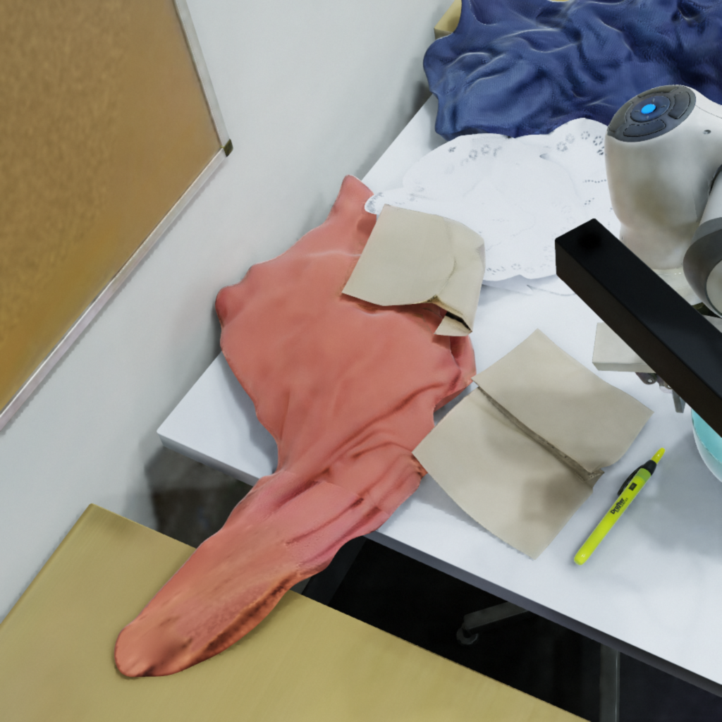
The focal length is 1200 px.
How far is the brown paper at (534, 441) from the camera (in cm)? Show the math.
Actual span ~ 16.0 cm
Edges: (472, 391), (592, 489)
Span in pixels = sqrt((592 - 472)**2 + (489 - 391)**2) = 155 px
Distance from the camera = focal length * actual span / span in pixels = 1200 * 16.0 / 155 = 123.9 cm
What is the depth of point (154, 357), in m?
1.34
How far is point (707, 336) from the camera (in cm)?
43.4
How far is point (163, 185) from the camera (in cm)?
125.4
